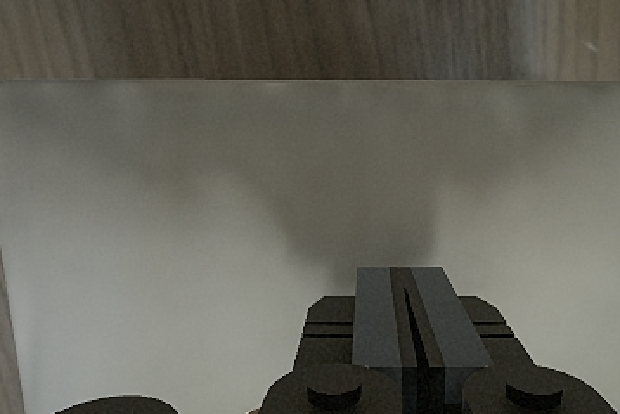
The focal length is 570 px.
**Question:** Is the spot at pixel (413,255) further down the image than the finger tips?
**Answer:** No.

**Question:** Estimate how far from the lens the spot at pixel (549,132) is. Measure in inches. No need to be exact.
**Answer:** Close to 4 inches.

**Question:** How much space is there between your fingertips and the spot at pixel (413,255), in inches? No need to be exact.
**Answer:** Something like 1 inch.

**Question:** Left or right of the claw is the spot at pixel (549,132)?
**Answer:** Right!

